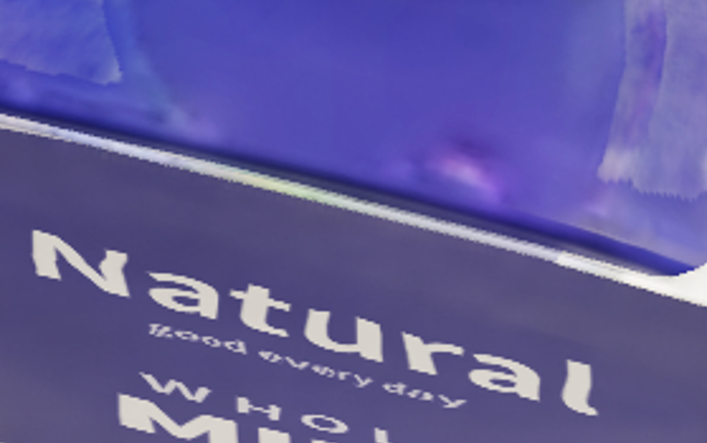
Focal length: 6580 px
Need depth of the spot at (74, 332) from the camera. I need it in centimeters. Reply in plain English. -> Estimated at 57.1 cm.
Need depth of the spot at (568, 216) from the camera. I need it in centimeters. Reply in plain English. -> Estimated at 51.8 cm.
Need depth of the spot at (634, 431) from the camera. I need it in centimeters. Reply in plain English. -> Estimated at 55.8 cm.
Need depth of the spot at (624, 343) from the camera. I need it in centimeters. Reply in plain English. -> Estimated at 53.7 cm.
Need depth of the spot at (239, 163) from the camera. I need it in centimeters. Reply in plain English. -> Estimated at 52.2 cm.
